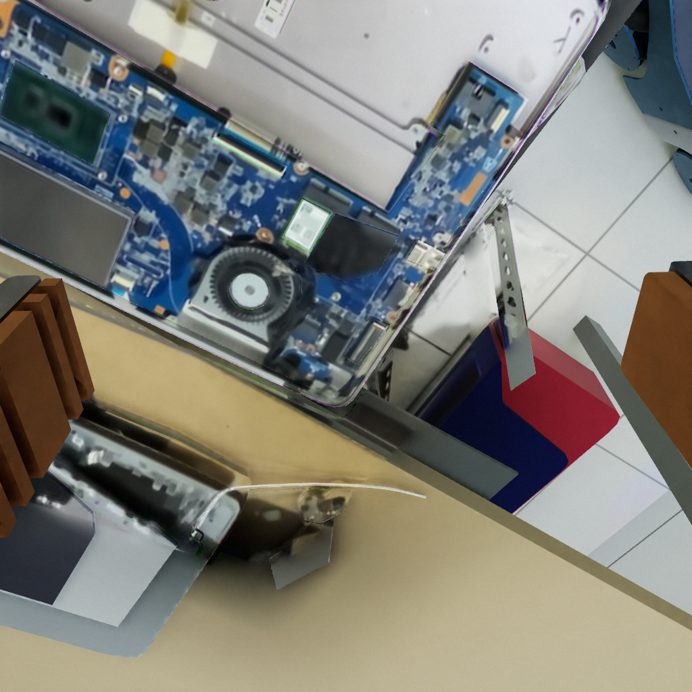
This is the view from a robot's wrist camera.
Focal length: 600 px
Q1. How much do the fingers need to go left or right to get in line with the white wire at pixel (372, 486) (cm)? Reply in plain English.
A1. Centering the tool tip on the white wire at pixel (372, 486) calls for a sideways translation of 1.7 cm to the right.

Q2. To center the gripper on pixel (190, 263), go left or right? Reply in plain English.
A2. Relative to my fingers, pixel (190, 263) is on my left.

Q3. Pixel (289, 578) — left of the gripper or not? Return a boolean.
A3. true

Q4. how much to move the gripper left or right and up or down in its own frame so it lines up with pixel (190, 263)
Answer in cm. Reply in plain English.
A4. Aligning the claw with pixel (190, 263) in the end effector's frame takes 7.4 cm to the left and 8.1 cm down.

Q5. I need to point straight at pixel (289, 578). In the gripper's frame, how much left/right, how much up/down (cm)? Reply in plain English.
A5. To line the gripper up with pixel (289, 578) in its own frame, it should move 3.7 cm to the left and 30.8 cm down.

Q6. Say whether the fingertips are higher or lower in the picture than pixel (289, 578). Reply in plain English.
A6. In the picture, the fingertips appear higher than pixel (289, 578).

